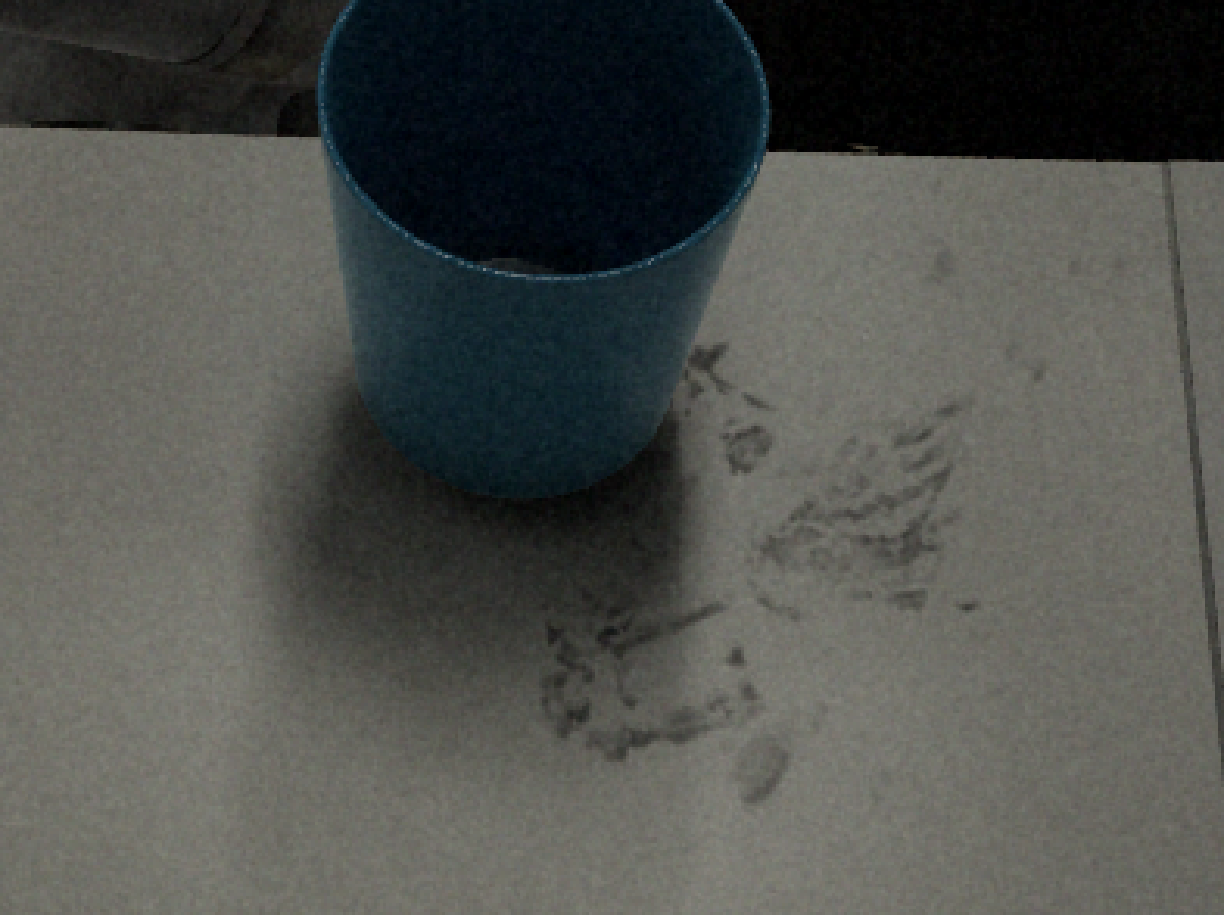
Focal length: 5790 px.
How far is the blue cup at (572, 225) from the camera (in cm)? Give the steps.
Real size ≈ 7.3 cm
Opposite edges: (317, 127), (715, 281)
Apparent size = √((715 − 317)² + (281 − 127)²) = 427 px
Depth = focal length × real size ÷ apparent size = 5790 × 7.3 ÷ 427 = 99.0 cm
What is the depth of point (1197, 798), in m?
0.996
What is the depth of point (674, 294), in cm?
97.9
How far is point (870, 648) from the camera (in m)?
1.015
